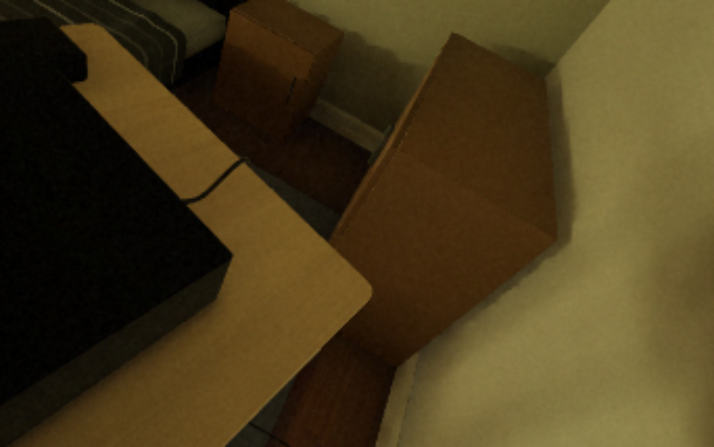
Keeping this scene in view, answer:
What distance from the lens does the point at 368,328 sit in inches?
58.60

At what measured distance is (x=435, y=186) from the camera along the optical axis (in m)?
1.061

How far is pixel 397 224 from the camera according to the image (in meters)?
1.168

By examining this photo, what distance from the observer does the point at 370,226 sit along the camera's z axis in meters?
1.202

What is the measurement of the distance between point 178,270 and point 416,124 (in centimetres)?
92.0

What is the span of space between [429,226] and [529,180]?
1.001 feet

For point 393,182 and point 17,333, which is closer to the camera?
point 17,333

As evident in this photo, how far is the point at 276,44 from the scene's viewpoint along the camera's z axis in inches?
71.27

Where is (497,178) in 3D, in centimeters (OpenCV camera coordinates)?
(36.1, -12.0, 113.4)

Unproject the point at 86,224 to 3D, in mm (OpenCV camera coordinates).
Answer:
(-236, 1, 333)

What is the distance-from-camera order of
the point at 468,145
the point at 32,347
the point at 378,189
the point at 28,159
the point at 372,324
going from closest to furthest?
the point at 32,347
the point at 28,159
the point at 378,189
the point at 468,145
the point at 372,324

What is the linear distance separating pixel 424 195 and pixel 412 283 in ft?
1.053

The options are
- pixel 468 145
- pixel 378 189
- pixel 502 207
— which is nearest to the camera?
pixel 502 207

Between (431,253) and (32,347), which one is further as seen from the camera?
(431,253)

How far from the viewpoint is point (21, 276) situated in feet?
0.933

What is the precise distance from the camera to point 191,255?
0.361 metres

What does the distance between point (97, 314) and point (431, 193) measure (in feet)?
2.894

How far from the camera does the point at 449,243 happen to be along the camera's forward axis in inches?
45.41

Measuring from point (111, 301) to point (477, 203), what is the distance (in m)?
0.898

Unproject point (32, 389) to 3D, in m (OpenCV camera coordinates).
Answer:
(-0.219, 0.113, 0.256)

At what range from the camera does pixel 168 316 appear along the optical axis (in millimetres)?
360

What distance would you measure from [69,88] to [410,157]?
2.491ft

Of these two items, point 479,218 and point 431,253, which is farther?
point 431,253
